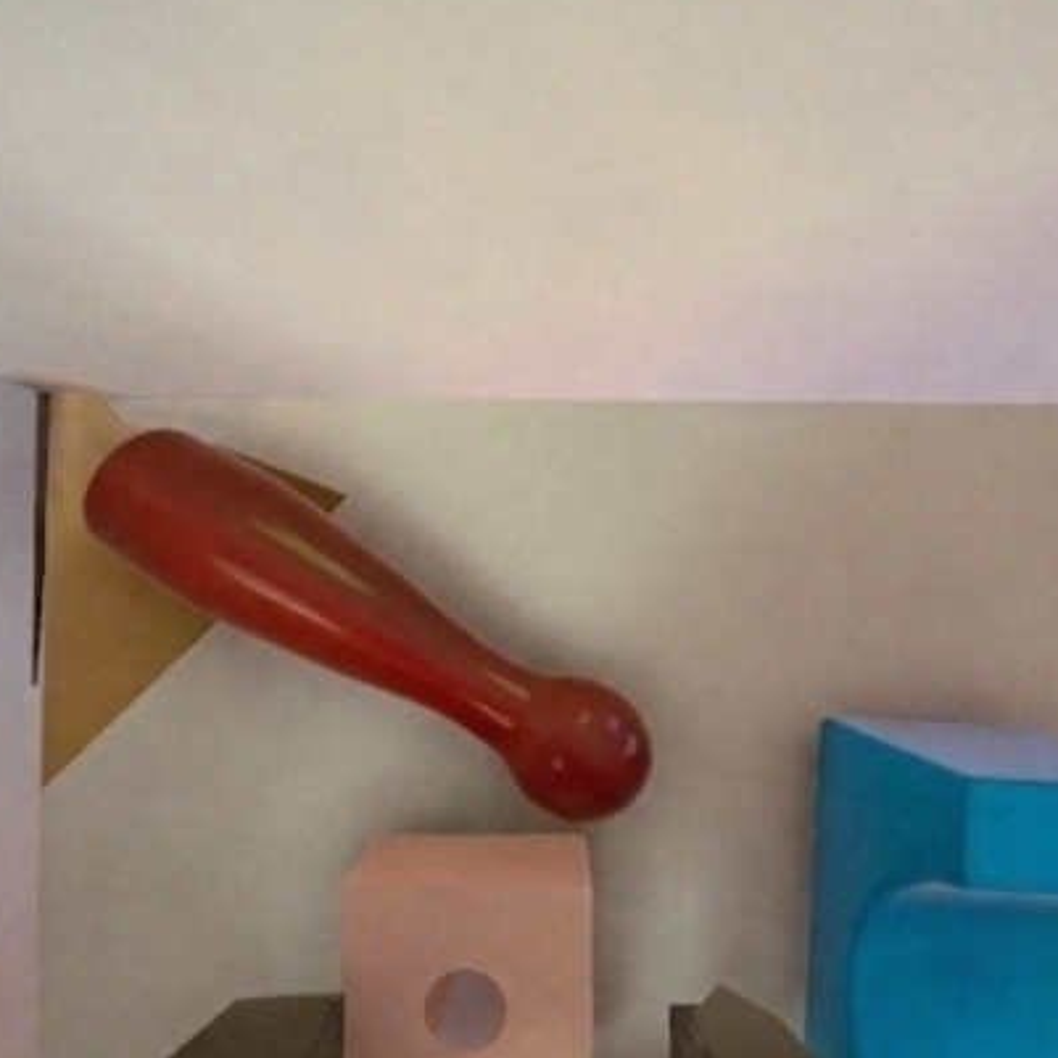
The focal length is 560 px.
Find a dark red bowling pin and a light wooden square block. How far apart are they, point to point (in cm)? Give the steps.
Dark red bowling pin: pixel (412, 647), depth ≈ 6.5 cm
Light wooden square block: pixel (402, 930), depth ≈ 6.5 cm
Gap in the image plane ≈ 3.3 cm
Depth gap = 6.5 − 6.5 = 0.0 cm
Distance = √(gap in the image plane² + depth gap²) = √(3.3² + 0.0²) = 3.3 cm
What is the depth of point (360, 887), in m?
0.065
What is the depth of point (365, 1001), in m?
0.065
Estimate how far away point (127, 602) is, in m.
0.080
